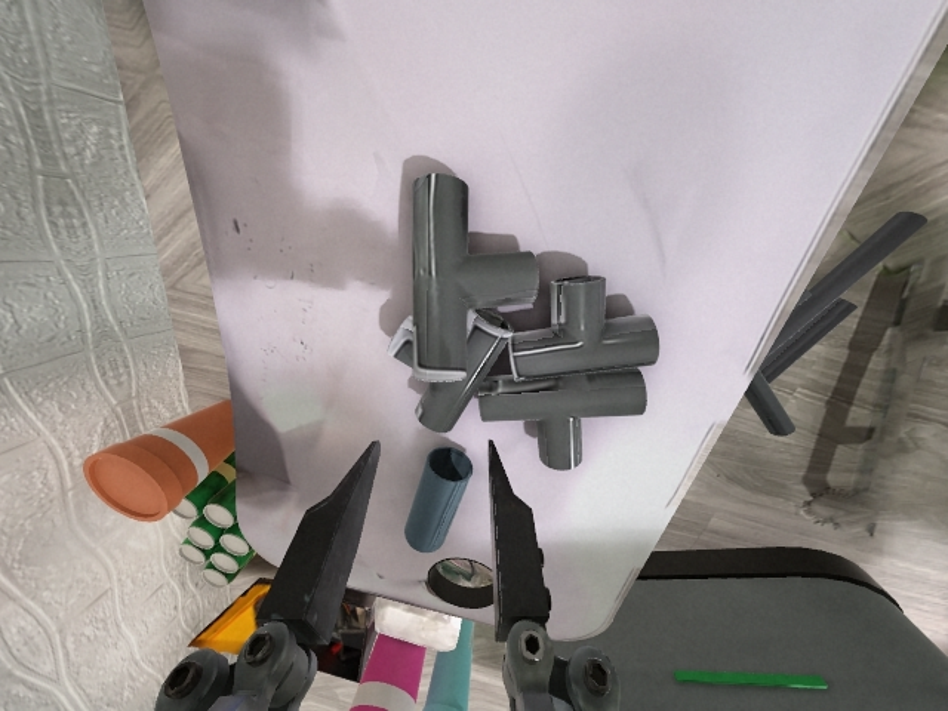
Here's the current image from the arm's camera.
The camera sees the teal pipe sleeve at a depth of 9 inches.
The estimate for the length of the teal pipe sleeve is 3 inches.
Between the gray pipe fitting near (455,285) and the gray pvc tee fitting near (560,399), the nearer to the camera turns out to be the gray pipe fitting.
